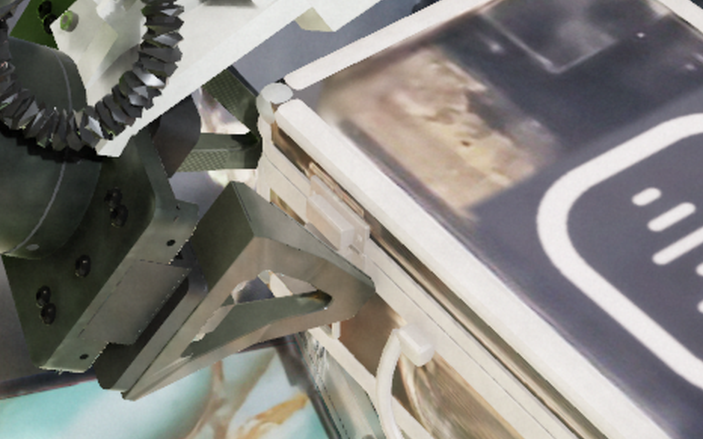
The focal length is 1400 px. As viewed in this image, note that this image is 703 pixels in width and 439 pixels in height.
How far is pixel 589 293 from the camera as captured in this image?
15.19 inches

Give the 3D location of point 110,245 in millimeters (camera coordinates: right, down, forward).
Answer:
(-60, 6, 352)

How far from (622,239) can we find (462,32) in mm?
97

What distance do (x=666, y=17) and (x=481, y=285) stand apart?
0.458 ft

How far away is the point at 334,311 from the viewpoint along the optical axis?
0.421 metres

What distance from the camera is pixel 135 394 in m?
0.385

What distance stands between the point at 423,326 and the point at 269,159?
76 millimetres

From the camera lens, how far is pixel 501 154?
0.420 meters

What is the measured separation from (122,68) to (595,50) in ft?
0.556

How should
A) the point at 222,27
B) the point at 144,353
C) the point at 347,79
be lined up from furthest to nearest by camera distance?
the point at 347,79 → the point at 144,353 → the point at 222,27

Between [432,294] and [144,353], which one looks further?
[432,294]

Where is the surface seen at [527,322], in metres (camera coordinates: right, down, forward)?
(0.047, 0.028, 0.376)

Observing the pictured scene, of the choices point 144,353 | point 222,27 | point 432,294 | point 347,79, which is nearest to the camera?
point 222,27

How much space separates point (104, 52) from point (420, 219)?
0.101m

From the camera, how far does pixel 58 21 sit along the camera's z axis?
382 mm

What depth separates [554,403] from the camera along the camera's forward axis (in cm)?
37.5

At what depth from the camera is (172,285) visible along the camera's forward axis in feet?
1.184

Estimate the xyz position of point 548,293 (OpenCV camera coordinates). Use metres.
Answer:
(0.054, 0.020, 0.385)

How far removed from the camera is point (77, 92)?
0.362 metres

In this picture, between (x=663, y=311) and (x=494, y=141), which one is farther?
(x=494, y=141)

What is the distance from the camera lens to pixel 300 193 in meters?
0.438

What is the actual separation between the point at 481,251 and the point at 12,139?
0.434 ft
